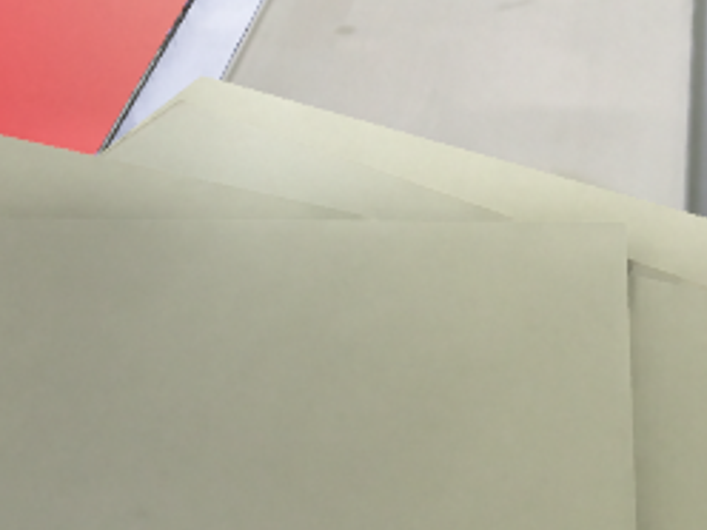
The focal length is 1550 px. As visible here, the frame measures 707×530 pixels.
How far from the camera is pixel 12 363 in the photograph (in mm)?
220

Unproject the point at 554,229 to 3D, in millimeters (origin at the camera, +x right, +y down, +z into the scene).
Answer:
(30, -5, 235)

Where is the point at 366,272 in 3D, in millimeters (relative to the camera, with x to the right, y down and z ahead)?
(2, 1, 230)

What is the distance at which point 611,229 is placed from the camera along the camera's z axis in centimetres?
23.4

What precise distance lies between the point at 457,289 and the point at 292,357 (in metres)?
0.027

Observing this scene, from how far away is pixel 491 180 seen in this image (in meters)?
0.258

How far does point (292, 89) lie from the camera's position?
0.419 meters

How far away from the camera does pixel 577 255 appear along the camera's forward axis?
229 mm

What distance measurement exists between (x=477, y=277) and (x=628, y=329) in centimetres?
2.4

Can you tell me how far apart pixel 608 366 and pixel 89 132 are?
22.3 cm

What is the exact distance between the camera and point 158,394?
213mm

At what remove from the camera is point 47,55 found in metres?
0.436

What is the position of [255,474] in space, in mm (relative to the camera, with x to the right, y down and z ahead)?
(-13, 27, 199)

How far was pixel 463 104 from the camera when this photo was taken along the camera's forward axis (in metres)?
0.406

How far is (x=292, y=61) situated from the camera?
1.415 feet
